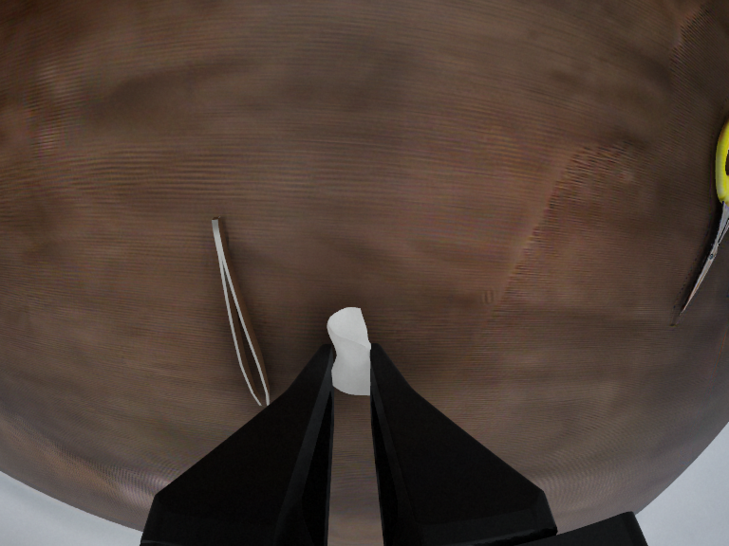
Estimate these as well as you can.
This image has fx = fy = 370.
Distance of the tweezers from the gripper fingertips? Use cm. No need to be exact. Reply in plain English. The separation between the fingertips and the tweezers measures 5 cm.
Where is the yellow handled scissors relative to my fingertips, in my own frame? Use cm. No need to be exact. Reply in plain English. The hand-frame displacement from the fingertips to the yellow handled scissors is 15 cm to the right, 8 cm up and 1 cm forward.
